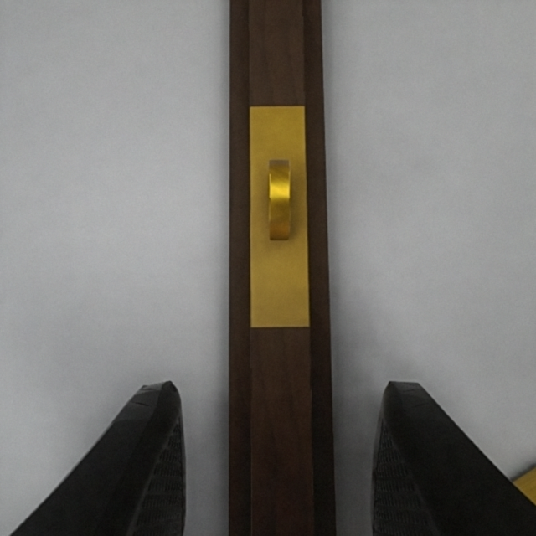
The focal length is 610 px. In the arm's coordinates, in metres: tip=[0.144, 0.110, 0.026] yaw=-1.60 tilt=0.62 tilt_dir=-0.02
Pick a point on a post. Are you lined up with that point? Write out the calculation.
Post: at (273, 33)
Going straight down, the gripper lands at: (276, 422)
Gap right in the picture ≈ 0.000 m
Gap up in the picture ≈ 0.084 m
Picture right, in the arm's axes = (cos(yaw), sin(yaw)) = (cos(-1.60), sin(-1.60)) = (-0.029, -1.000)
Picture up, in the arm's axes = (-sin(yaw), cos(yaw)) = (1.000, -0.029)
Move = gap right × picture right + gap up × picture up = 0.000 × (-0.029, -1.000) + 0.084 × (1.000, -0.029) = (0.084, -0.002) m
Target = tip + move = (0.144, 0.110) + (0.084, -0.002) = (0.228, 0.108) m
Distance to move = √(0.084² + (-0.002)²) = 0.084 m
Lined up (within 0.02 m)? 0.084 ≥ 0.02, so no
